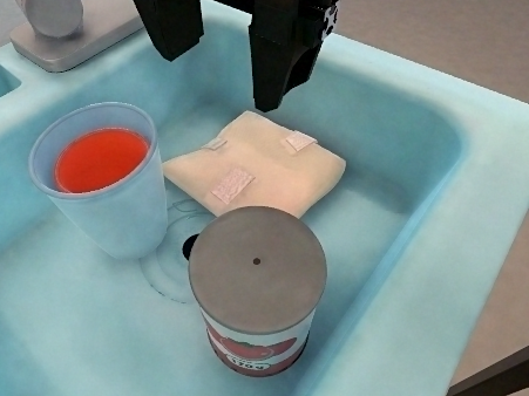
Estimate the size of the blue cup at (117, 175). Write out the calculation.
Actual size ≈ 7.0 cm
Opposite edges: (59, 118), (167, 224)
Apparent size = √((167 - 59)² + (224 - 118)²) = 151 px
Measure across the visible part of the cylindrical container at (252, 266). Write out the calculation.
Actual size ≈ 4.3 cm
Opposite edges: (200, 310), (327, 267)
Apparent size = √((327 - 200)² + (310 - 267)²) = 134 px
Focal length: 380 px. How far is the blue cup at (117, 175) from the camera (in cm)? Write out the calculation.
Distance = focal length × actual size / apparent size = 380 × 7.0 / 151 = 17.6 cm
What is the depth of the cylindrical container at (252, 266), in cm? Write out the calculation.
Distance = focal length × actual size / apparent size = 380 × 4.3 / 134 = 12.2 cm
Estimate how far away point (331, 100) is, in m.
0.21
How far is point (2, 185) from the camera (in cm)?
18.7
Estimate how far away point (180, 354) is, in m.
0.17
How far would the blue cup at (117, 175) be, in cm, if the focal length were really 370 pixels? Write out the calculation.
Distance = focal length × actual size / apparent size = 370 × 7.0 / 151 = 17.2 cm
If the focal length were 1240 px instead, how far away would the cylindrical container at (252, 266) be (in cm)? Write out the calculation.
Distance = focal length × actual size / apparent size = 1240 × 4.3 / 134 = 39.8 cm
